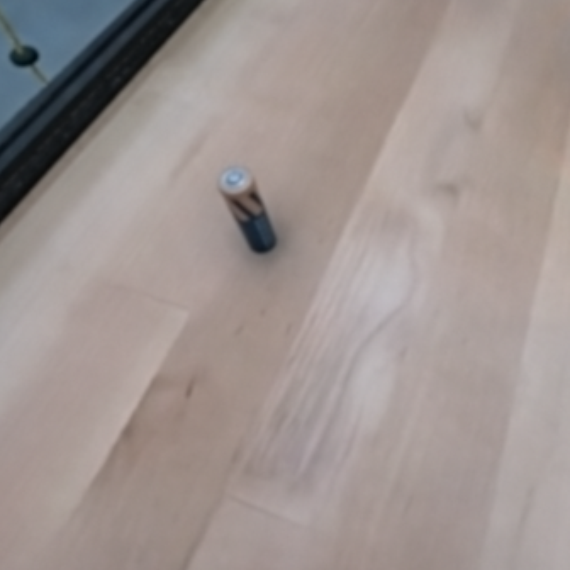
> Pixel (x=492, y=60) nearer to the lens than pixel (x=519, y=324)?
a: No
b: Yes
a
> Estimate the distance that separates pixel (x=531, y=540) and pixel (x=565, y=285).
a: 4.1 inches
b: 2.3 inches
a
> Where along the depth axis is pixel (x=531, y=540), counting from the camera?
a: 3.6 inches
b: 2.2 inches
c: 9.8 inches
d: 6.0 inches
d
